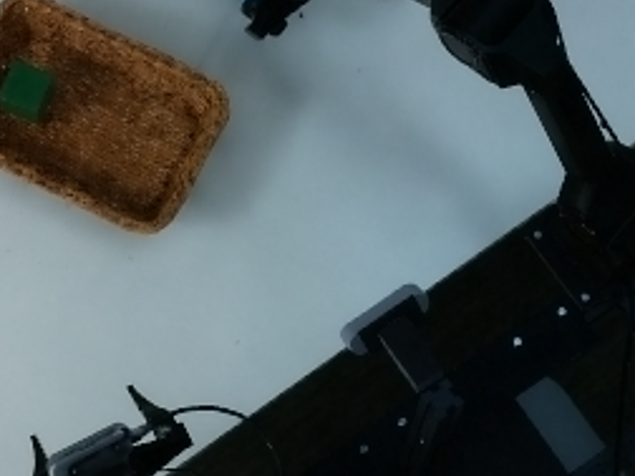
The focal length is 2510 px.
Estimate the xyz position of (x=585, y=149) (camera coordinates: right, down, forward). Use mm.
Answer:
(272, -89, 2557)

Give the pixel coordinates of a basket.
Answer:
(210, 107)

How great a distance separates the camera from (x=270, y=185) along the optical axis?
286.8 centimetres

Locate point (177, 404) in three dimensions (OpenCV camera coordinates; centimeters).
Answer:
(-15.7, 18.6, 280.3)

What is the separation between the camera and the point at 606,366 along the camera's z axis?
3592 millimetres

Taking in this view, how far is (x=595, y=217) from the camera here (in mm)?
2623

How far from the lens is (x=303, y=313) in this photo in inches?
111.50

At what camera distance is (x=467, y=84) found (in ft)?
9.524

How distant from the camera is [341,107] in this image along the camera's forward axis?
2892 millimetres

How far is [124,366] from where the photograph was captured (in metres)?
2.812

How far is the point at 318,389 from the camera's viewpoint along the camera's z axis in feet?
11.723

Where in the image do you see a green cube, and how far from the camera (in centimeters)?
(31, 96), 281.7 centimeters
